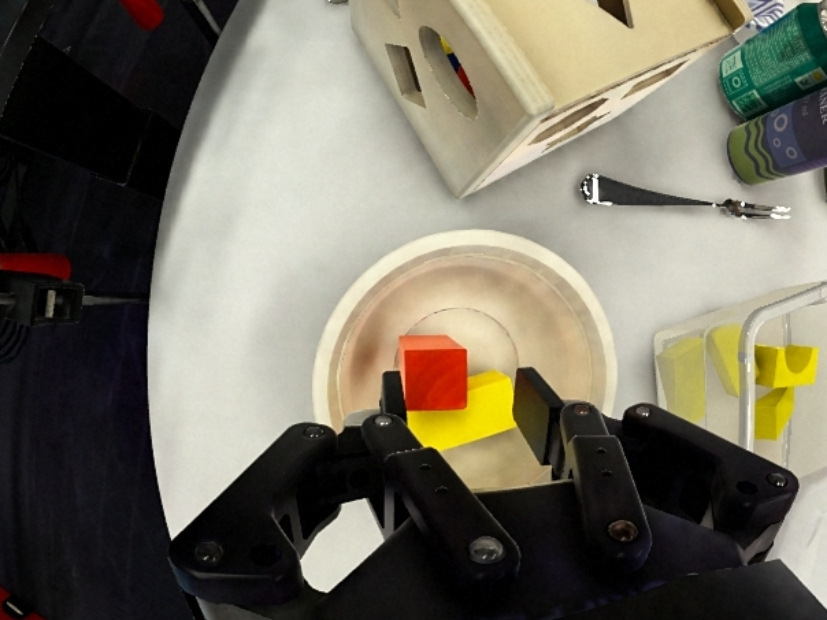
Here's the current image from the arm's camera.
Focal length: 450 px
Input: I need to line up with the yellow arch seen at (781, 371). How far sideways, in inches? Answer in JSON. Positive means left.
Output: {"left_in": -10.4}
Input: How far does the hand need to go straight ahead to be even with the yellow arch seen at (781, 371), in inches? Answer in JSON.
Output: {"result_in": 2.2}
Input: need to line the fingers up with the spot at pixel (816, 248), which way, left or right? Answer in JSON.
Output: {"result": "right"}
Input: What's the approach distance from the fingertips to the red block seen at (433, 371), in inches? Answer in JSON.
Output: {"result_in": 1.3}
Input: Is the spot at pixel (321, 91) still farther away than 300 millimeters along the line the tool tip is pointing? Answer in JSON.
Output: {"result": false}
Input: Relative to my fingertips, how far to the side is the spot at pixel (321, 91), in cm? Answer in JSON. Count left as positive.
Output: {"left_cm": 6.5}
